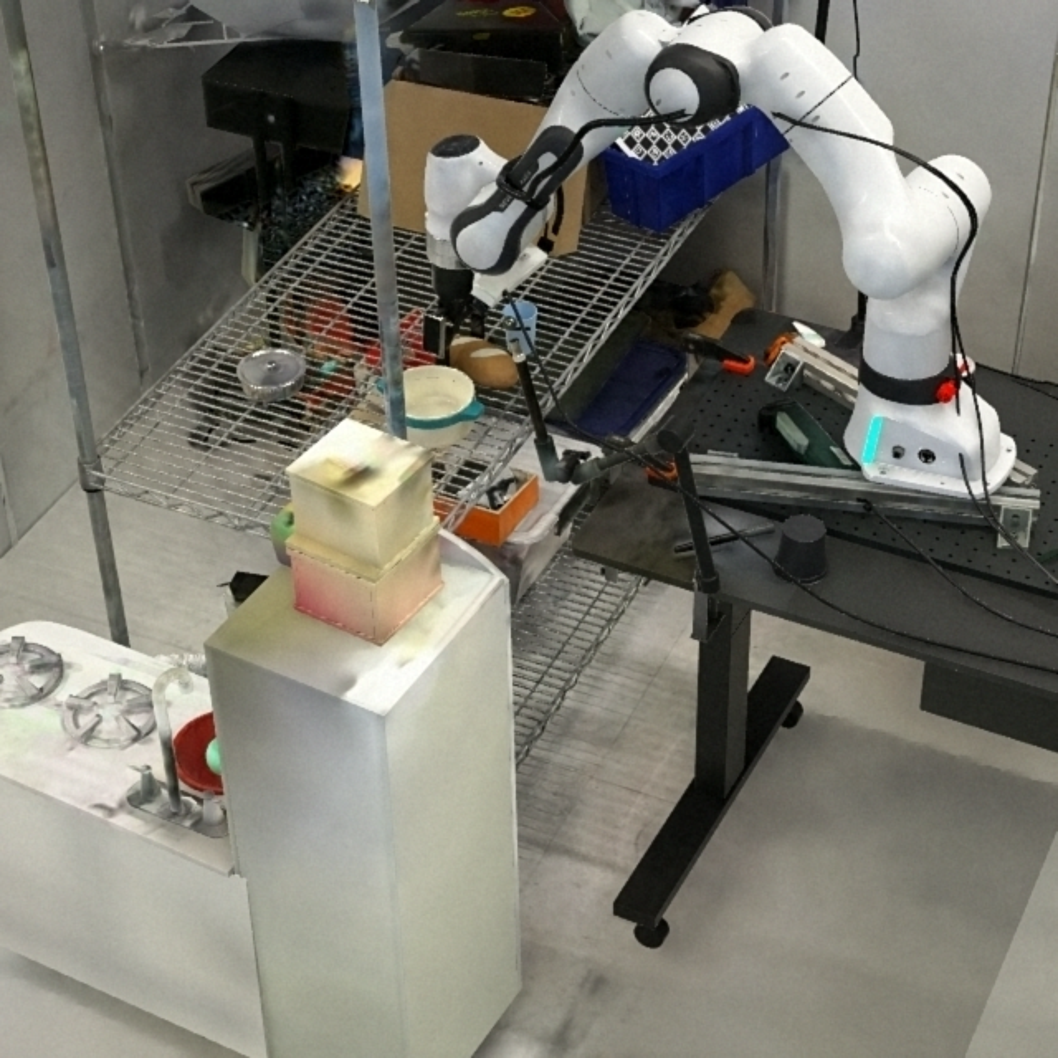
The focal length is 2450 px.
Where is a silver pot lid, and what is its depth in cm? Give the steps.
Location: (265, 367)
Edge pixels: (236, 367), (305, 367)
Size in pixels = 305 - 236 = 69 px
Actual size ≈ 9.9 cm
Depth = focal length * actual size / size in pixels = 2450 * 9.9 / 69 = 351.5 cm
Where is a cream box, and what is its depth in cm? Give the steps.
Location: (344, 495)
Edge pixels: (284, 470), (431, 528)
Size in pixels = sqrt((431 - 284)^2 + (528 - 470)^2) = 158 px
Actual size ≈ 19.4 cm
Depth = focal length * actual size / size in pixels = 2450 * 19.4 / 158 = 300.8 cm
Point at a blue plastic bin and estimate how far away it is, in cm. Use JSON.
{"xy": [713, 159], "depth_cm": 380.5}
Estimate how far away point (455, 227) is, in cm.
324.4
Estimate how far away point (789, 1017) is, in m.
3.527
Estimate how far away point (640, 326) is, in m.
4.282
